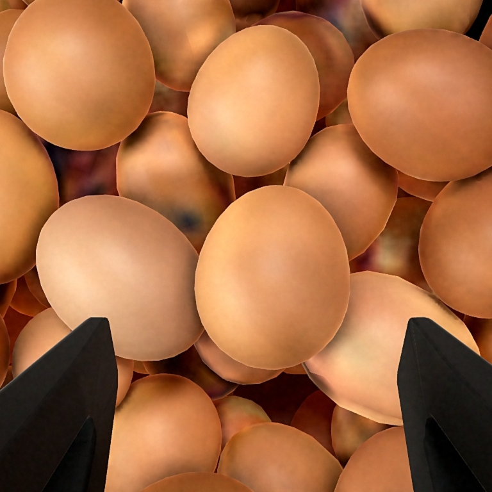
I need to center on pixel x=368, y=188. Shift left or right?

That's right.

Is the closest approach of the TCP's axis to the brown egg @ x=291, y=291 within 2 inches?

yep

how far forward must the claw go to be level with pixel x=475, y=346

It's 2.0 inches.

Need depth of the brown egg @ x=291, y=291 from the camera.

Roughly 5.2 inches.

